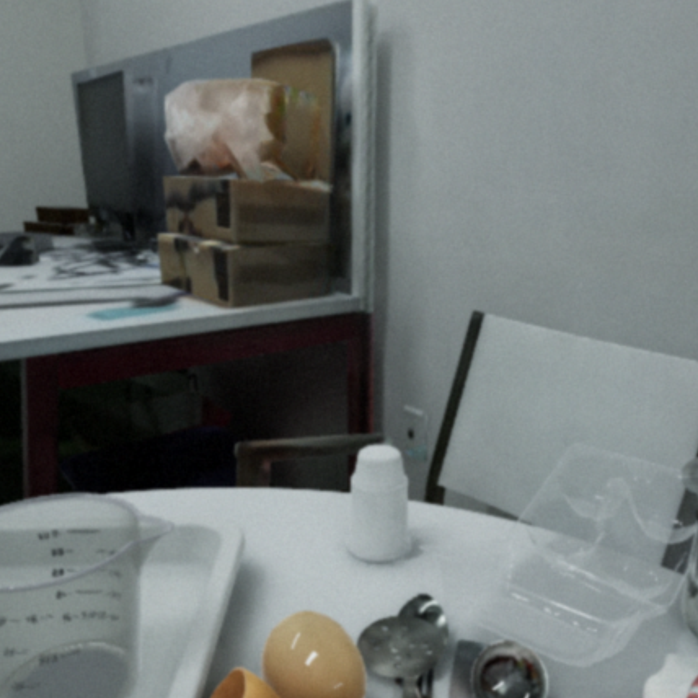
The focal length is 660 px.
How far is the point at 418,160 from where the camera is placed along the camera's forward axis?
51.53 inches

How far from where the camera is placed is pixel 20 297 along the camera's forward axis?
136.4 centimetres

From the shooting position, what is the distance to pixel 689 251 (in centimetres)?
89.1

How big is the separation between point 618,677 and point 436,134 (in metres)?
1.09

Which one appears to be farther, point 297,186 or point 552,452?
point 297,186

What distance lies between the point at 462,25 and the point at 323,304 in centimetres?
54.4

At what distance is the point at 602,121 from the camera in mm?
978

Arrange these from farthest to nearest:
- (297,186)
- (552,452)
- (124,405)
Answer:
(124,405)
(297,186)
(552,452)

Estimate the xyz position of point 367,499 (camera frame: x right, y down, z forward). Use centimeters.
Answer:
(1.2, 9.9, 42.5)

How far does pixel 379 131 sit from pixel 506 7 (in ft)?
1.20

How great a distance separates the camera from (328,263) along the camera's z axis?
1.38m

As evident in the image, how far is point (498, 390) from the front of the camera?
1.05 m

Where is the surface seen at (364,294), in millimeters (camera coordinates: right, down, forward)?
(34, -109, 1383)

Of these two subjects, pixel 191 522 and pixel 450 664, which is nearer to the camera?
pixel 450 664

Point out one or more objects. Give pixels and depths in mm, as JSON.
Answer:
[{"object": "clear plastic container", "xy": [610, 568], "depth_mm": 403}, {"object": "clear jug", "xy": [39, 604], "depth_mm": 265}]

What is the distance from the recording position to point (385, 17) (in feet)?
4.37

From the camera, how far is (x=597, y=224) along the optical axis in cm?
100.3

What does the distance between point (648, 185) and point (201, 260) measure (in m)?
0.83
